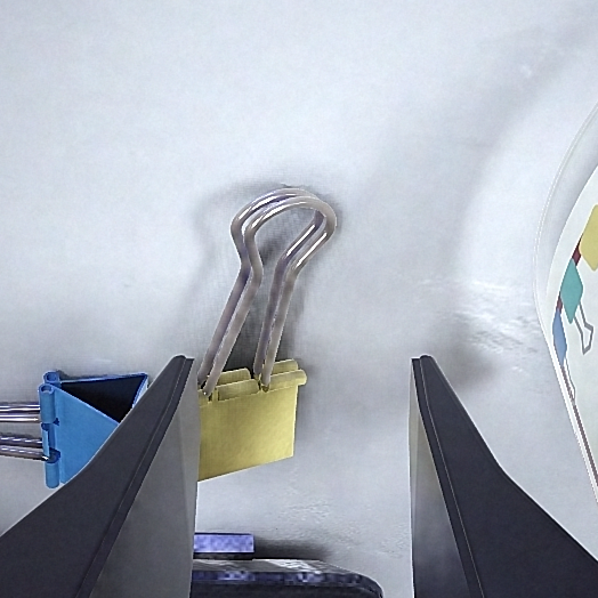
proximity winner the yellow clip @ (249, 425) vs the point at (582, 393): the point at (582, 393)
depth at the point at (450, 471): 0.093 meters
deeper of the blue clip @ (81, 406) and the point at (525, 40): the blue clip @ (81, 406)
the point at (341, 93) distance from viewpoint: 0.118 meters
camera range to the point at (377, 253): 0.137 meters
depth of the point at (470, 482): 0.092 meters
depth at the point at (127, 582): 0.089 meters
